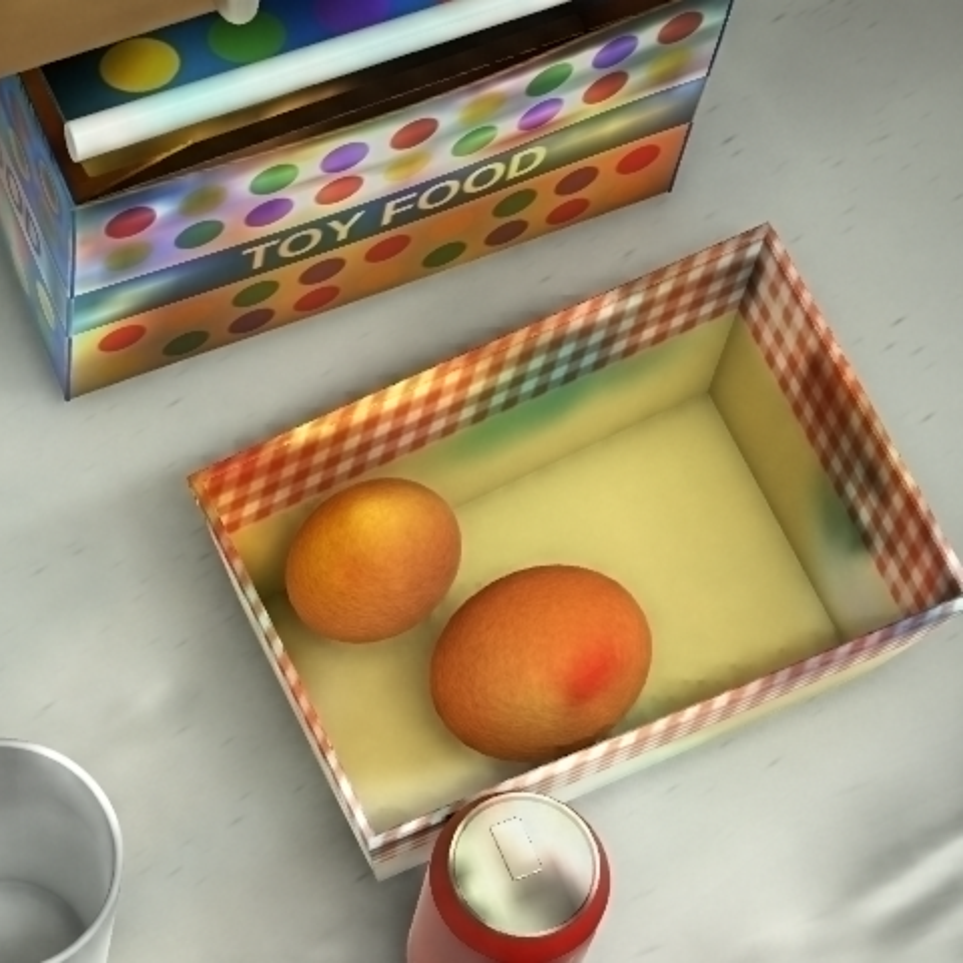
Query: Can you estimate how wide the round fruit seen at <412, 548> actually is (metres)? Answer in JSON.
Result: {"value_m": 0.08}
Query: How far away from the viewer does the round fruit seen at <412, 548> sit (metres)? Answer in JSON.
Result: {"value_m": 1.32}
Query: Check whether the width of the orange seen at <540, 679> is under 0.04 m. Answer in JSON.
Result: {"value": false}
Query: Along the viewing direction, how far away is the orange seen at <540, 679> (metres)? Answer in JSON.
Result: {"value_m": 1.31}
